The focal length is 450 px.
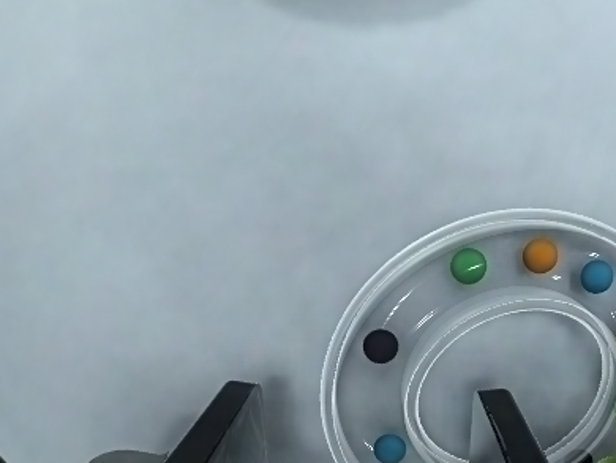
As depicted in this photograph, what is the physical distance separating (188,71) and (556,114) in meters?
0.089

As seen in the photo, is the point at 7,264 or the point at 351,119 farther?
the point at 7,264

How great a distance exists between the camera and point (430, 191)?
96 mm

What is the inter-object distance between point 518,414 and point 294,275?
0.058 metres

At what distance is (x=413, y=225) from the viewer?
98mm

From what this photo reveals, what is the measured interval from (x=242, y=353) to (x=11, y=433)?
0.374 ft

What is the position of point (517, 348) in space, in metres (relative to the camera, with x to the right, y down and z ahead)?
(0.048, 0.029, 0.096)

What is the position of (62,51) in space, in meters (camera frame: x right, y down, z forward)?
(-0.075, -0.048, 0.113)

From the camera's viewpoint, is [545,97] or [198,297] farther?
[198,297]

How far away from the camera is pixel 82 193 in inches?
4.54

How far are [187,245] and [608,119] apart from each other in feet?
0.348

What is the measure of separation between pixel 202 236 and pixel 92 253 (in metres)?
0.036

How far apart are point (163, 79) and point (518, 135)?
3.45 inches

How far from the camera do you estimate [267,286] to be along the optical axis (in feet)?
0.350

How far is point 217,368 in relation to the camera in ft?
0.369

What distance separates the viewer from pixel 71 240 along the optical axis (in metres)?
0.118

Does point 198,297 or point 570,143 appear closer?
point 570,143

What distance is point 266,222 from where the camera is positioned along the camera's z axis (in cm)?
10.5

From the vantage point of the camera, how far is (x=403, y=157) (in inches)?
3.79

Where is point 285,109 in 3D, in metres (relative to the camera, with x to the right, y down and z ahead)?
(-0.006, -0.028, 0.101)

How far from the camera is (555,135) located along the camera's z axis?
8.8cm
